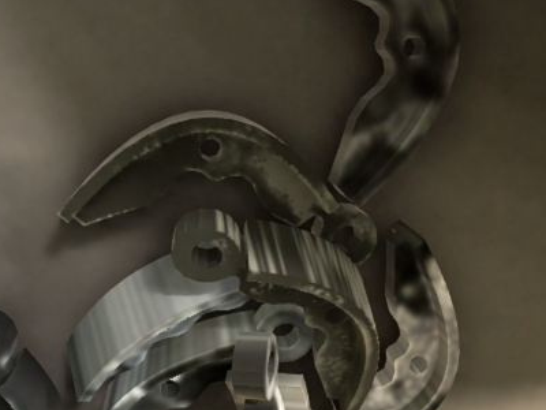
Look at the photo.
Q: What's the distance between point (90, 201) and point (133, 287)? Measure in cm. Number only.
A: 2.8
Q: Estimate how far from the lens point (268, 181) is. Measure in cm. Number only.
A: 16.2
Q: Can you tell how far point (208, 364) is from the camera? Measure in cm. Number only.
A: 17.2
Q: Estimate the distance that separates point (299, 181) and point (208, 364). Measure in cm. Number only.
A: 5.8
